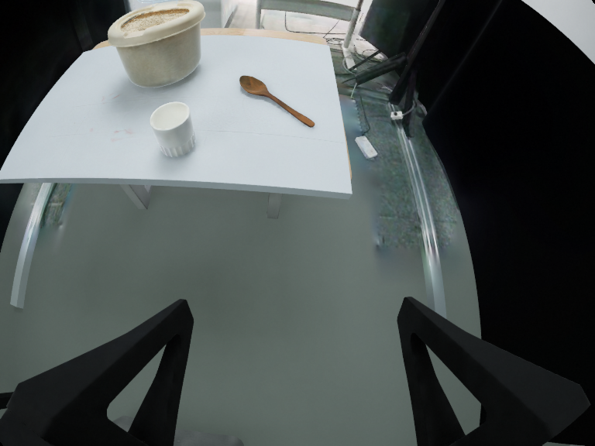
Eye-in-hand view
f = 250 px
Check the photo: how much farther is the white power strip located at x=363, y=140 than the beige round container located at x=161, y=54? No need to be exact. Around 101 cm deeper.
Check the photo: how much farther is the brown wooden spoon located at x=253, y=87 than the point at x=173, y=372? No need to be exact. Around 38 cm deeper.
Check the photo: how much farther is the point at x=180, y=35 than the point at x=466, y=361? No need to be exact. Around 29 cm deeper.
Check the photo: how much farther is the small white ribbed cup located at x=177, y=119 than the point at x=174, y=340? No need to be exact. Around 28 cm deeper.
